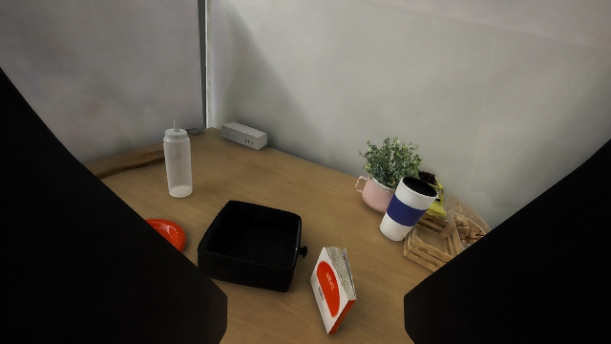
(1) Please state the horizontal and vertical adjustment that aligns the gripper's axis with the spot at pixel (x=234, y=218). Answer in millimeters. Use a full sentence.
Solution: To line the gripper up with the spot at pixel (x=234, y=218) in its own frame, it should move 167 millimeters left and 32 millimeters down.
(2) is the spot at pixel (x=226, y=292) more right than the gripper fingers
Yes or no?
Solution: no
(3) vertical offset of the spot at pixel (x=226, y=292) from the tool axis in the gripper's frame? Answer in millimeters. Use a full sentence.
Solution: The up/down move of the end effector in its own frame that lines it up with the spot at pixel (x=226, y=292) is 135 millimeters down.
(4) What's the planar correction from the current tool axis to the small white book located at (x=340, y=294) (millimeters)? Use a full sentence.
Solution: Aligning the claw with the small white book located at (x=340, y=294) in gripper coordinates takes 46 millimeters right and 112 millimeters down.
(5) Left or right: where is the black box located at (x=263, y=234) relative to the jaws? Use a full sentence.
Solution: With respect to the fingers, the black box located at (x=263, y=234) is located on the left.
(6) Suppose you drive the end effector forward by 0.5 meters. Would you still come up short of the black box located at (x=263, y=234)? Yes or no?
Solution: no
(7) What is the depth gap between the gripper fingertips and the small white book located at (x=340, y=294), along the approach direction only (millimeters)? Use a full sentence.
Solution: The axial distance from the jaws to the small white book located at (x=340, y=294) is 221 millimeters.
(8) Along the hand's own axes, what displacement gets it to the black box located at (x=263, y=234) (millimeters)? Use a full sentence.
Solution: In the end effector's own frame, reaching the black box located at (x=263, y=234) takes a move of 98 millimeters left, 65 millimeters down and 372 millimeters forward.
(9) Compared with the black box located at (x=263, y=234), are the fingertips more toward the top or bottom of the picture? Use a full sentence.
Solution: The fingertips are closer to the bottom edge than the black box located at (x=263, y=234).
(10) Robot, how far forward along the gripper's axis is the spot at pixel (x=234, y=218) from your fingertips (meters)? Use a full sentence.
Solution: Projected onto the approach axis, the distance from the fingertips to the spot at pixel (x=234, y=218) comes to 0.386 meters.
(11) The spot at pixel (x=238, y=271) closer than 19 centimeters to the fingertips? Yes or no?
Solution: no
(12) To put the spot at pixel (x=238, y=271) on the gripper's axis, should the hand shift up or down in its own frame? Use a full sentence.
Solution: In the gripper's frame, the vertical direction toward the spot at pixel (x=238, y=271) is down.
